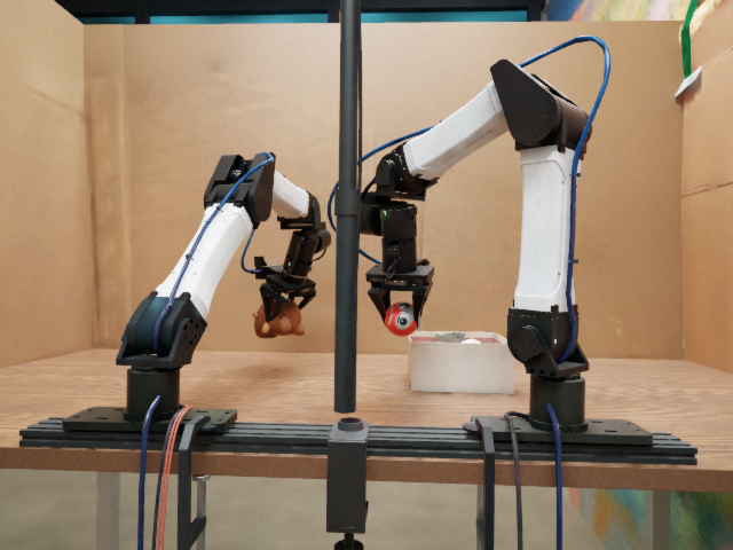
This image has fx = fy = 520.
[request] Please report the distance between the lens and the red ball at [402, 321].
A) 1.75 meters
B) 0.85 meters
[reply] B
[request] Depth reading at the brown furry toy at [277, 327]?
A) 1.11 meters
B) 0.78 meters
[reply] A
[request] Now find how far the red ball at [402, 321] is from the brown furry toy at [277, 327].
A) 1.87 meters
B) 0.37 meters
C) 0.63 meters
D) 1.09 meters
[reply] B
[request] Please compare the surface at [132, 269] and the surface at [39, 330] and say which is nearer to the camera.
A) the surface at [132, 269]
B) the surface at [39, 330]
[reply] B
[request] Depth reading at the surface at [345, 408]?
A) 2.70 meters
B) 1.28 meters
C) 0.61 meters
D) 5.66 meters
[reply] C
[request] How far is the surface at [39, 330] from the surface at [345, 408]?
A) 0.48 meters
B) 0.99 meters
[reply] B
